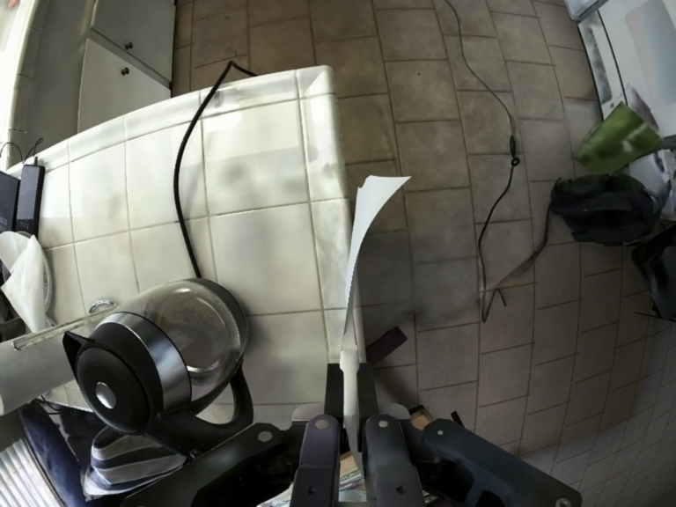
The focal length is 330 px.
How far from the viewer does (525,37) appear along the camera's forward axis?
1.243 meters

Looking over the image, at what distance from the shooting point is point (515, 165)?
1302 mm

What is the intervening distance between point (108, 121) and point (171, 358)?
0.449 meters

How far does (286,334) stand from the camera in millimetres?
475

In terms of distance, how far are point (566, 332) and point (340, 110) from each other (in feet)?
5.106

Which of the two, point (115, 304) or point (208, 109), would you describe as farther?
point (115, 304)

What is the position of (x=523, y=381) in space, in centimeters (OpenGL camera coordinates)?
(95.2, -65.8, -142.0)

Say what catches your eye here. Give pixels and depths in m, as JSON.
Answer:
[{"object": "white paper sheet", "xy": [371, 203], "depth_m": 0.185}, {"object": "glass electric kettle", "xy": [157, 397], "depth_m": 0.249}, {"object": "metal paper towel holder", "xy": [100, 312], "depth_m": 0.432}, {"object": "backpack", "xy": [594, 211], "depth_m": 1.024}, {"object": "kettle stand cable", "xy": [195, 118], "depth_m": 0.415}, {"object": "green bag", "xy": [633, 135], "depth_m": 0.952}]

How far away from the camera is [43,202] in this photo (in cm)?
47.6

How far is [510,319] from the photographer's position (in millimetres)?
1392

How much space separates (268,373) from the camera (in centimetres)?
48.4

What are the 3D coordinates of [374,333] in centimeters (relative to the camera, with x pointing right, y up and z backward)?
(16.2, -35.3, -142.6)

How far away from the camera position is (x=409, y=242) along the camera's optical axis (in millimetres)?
1379

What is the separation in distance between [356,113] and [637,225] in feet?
3.992

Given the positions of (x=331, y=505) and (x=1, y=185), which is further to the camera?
(x=1, y=185)

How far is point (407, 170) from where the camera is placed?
4.424 ft

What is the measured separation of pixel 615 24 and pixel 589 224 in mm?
1064

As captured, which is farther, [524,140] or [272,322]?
[524,140]
